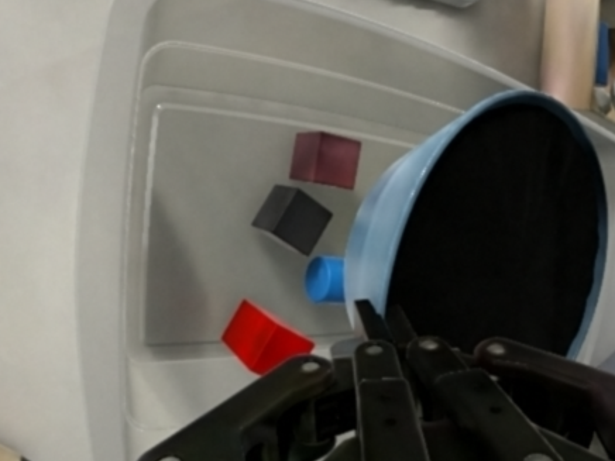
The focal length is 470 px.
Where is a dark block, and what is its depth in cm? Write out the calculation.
Pixel: (294, 222)
Edges: (265, 201), (321, 235)
Span in the image = √((321 - 265)² + (235 - 201)²) = 66 px
Actual span ≈ 3.8 cm
Depth = focal length × actual span / span in the image = 470 × 3.8 / 66 = 27.1 cm
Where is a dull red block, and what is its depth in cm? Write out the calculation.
Pixel: (336, 152)
Edges: (293, 153), (358, 164)
Span in the image = √((358 - 293)² + (164 - 153)²) = 66 px
Actual span ≈ 3.8 cm
Depth = focal length × actual span / span in the image = 470 × 3.8 / 66 = 27.1 cm
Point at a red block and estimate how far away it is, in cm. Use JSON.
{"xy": [256, 324], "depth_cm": 25.5}
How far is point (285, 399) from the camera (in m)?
0.108
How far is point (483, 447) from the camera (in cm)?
8.1
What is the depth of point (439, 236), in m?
0.166
